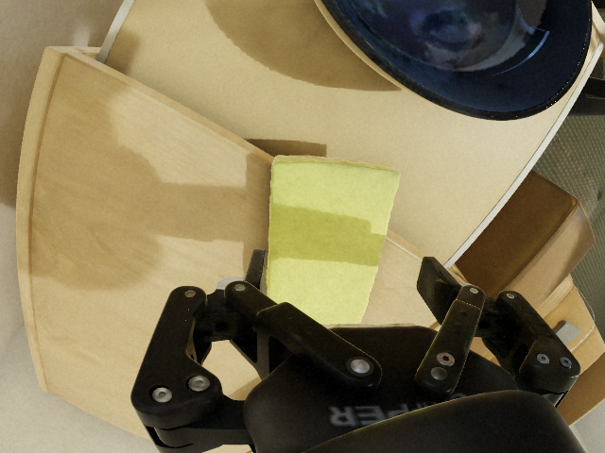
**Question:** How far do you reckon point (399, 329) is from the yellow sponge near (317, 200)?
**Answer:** approximately 88 mm

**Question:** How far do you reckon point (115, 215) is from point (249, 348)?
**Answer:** approximately 143 mm

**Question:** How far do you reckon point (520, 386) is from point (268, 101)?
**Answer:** approximately 204 mm

